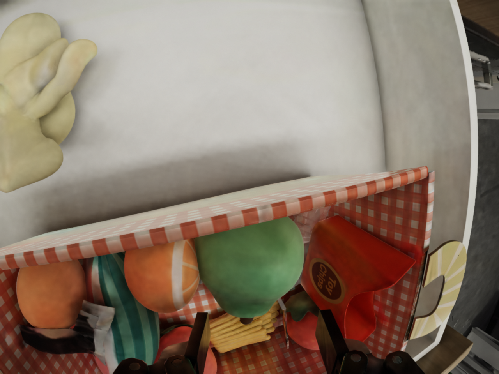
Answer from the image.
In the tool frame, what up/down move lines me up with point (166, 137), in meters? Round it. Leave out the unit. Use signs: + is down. -0.11
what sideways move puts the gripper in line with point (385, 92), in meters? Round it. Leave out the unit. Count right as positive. 0.11
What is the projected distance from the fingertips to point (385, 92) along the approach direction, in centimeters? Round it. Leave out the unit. 9
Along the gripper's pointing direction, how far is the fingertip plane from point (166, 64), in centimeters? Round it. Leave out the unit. 5
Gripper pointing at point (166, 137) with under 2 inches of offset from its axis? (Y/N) N
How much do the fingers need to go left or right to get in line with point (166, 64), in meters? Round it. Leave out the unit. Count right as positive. -0.07
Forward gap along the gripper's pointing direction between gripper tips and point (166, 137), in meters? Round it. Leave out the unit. 0.05
